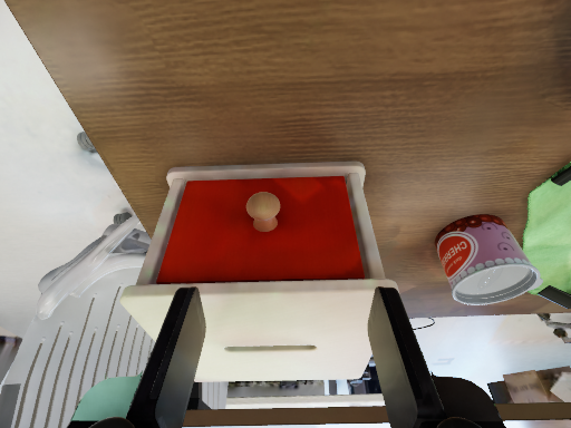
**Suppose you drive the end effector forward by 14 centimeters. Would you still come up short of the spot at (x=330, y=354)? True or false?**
False

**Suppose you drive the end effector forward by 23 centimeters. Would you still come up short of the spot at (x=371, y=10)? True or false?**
False

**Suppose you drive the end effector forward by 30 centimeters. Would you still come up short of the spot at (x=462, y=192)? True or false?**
False

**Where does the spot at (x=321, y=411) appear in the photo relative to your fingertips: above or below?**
Below

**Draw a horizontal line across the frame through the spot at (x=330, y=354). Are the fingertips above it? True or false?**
True

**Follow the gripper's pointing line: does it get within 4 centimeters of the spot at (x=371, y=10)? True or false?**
False

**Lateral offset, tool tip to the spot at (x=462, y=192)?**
14.4 centimeters to the right

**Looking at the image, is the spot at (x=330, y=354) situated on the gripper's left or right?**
Right

